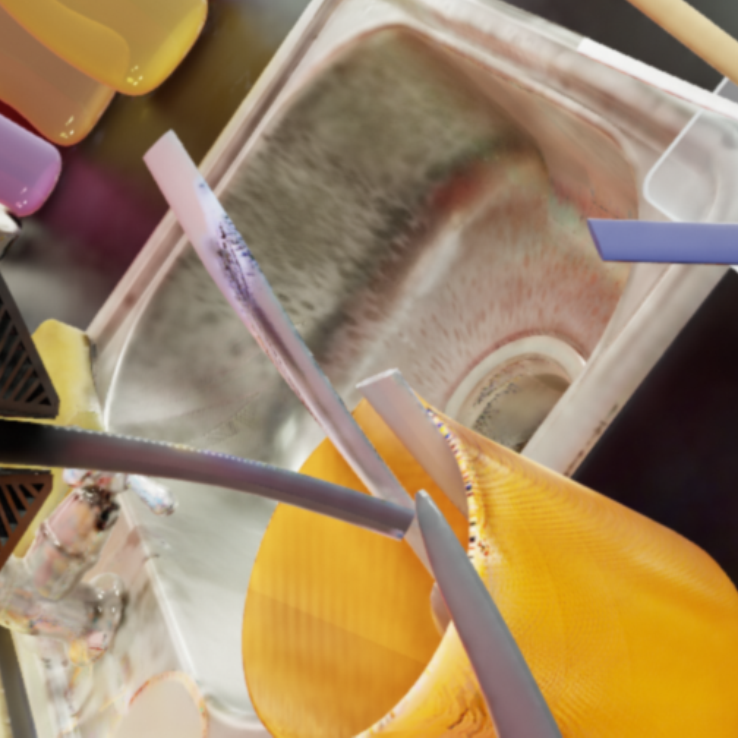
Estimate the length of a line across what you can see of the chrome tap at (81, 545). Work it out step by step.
Actual size: about 7.0 cm
Edges: (37, 636), (108, 492)
Size in pixels = sqrt((108 - 37)^2 + (636 - 492)^2) = 161 px
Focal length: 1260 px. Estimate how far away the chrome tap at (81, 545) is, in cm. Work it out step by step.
Depth = focal length * actual size / size in pixels = 1260 * 7.0 / 161 = 54.8 cm
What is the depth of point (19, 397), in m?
0.185
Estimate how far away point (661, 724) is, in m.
0.277
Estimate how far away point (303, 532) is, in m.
0.312
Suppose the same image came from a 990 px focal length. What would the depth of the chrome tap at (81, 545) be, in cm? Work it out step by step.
Depth = focal length * actual size / size in pixels = 990 * 7.0 / 161 = 43.0 cm
